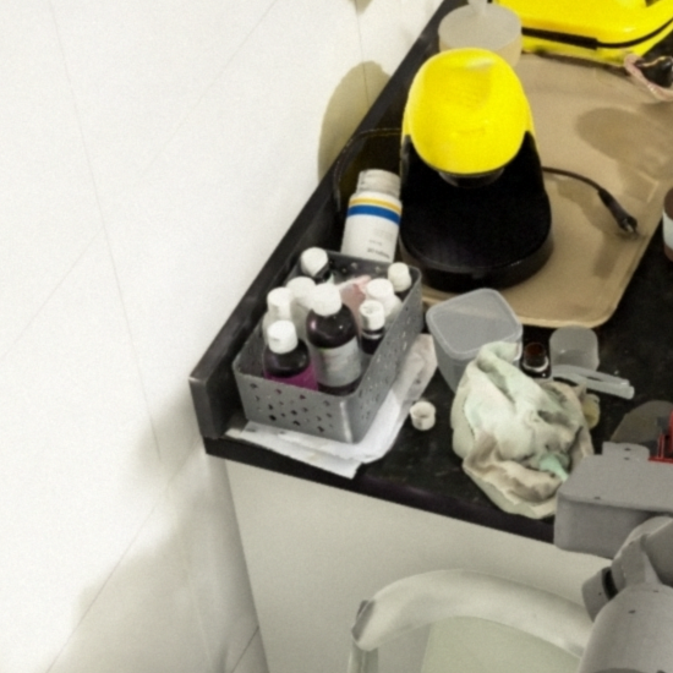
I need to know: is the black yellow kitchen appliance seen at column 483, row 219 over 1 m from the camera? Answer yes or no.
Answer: Yes.
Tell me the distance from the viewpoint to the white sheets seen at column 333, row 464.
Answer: 2.1 m.
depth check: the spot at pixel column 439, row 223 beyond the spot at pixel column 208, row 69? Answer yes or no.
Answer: Yes.
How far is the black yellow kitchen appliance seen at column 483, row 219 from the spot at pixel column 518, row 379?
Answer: 0.3 m.
